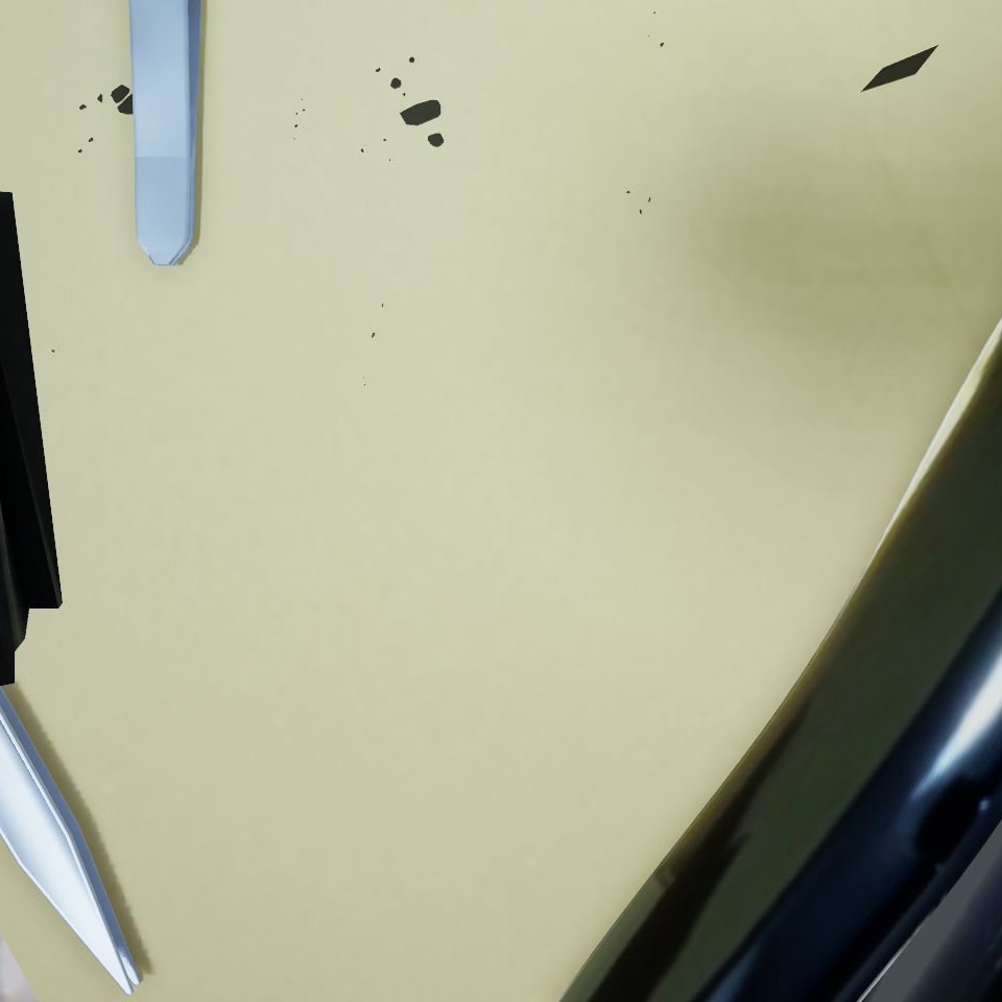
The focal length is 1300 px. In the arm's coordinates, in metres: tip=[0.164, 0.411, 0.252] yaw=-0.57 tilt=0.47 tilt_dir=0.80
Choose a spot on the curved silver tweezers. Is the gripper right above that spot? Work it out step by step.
Curved silver tweezers: at (168, 49)
Where the gripper would land: (527, 499)
Gap right in the picture ≈ -0.072 m
Gap up in the picture ≈ 0.080 m
Picture right, in the arm's axes = (cos(yaw), sin(yaw)) = (cos(-0.57), sin(-0.57)) = (0.842, -0.540)
Picture up, in the arm's axes = (-sin(yaw), cos(yaw)) = (0.540, 0.842)
Move = gap right × picture right + gap up × picture up = -0.072 × (0.842, -0.540) + 0.080 × (0.540, 0.842) = (-0.017, 0.106) m
Target = tip + move = (0.164, 0.411) + (-0.017, 0.106) = (0.147, 0.517) m
Length of the move = √((-0.017)² + 0.106²) = 0.107 m
Lined up (within 0.02 m)? 0.107 ≥ 0.02, so no
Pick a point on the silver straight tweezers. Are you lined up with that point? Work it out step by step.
Silver straight tweezers: at (12, 803)
Where the gripper would land: (527, 499)
Gap right in the picture ≈ -0.090 m
Gap up in the picture ≈ -0.061 m
Picture right, in the arm's axes = (cos(yaw), sin(yaw)) = (cos(-0.57), sin(-0.57)) = (0.842, -0.540)
Picture up, in the arm's axes = (-sin(yaw), cos(yaw)) = (0.540, 0.842)
Move = gap right × picture right + gap up × picture up = -0.090 × (0.842, -0.540) + (-0.061) × (0.540, 0.842) = (-0.109, -0.003) m
Target = tip + move = (0.164, 0.411) + (-0.109, -0.003) = (0.055, 0.408) m
Length of the move = √((-0.109)² + (-0.003)²) = 0.109 m
Lined up (within 0.02 m)? 0.109 ≥ 0.02, so no
